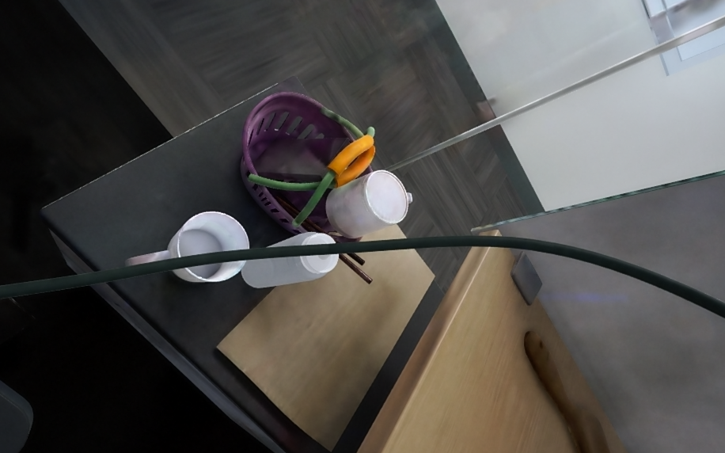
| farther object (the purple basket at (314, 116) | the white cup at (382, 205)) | The purple basket. |
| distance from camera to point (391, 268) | 61.8 cm. |
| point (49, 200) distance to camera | 76.2 cm. |
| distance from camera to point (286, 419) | 45.2 cm. |
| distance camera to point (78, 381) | 73.9 cm. |
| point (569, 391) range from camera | 49.5 cm. |
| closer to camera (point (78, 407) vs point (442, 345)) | Point (442, 345). |
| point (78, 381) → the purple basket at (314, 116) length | 78.3 cm. |
